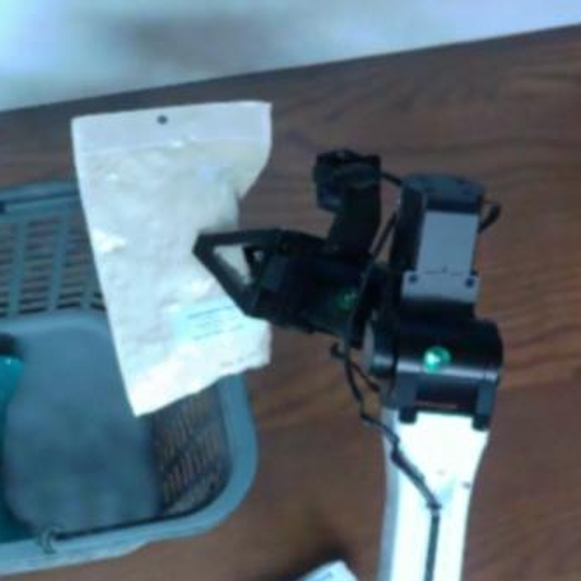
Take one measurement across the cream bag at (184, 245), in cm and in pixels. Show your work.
True size ≈ 21.6 cm
Edge pixels: (170, 108), (199, 391)
Apparent size = √((199 − 170)² + (391 − 108)²) = 284 px
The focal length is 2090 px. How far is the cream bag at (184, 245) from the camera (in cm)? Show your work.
Distance = focal length × true size ÷ apparent size = 2090 × 21.6 ÷ 284 = 159.0 cm
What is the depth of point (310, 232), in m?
1.987
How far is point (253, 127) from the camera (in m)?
1.587
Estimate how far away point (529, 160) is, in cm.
202.5
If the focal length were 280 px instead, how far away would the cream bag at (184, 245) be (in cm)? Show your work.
Distance = focal length × true size ÷ apparent size = 280 × 21.6 ÷ 284 = 21.3 cm
